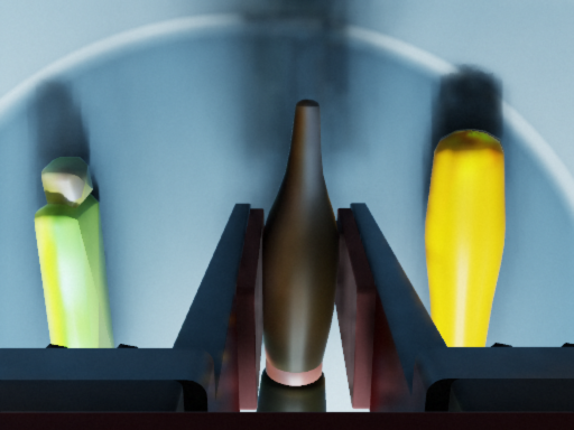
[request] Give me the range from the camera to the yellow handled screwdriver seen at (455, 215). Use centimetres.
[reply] The z-distance from the camera to the yellow handled screwdriver seen at (455, 215) is 14.3 cm.
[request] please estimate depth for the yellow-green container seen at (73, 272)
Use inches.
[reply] Measured from the camera, the yellow-green container seen at (73, 272) is 5.7 in away.
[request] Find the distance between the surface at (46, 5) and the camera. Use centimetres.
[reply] The surface at (46, 5) is at a depth of 13.5 cm.
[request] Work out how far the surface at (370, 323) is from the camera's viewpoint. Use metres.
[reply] From where the picture was taken, the surface at (370, 323) is about 0.099 m away.
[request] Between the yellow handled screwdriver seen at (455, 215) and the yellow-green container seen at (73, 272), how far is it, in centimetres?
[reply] The distance separating the yellow-green container seen at (73, 272) and the yellow handled screwdriver seen at (455, 215) is roughly 9.2 cm.
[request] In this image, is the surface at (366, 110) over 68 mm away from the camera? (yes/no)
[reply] Yes
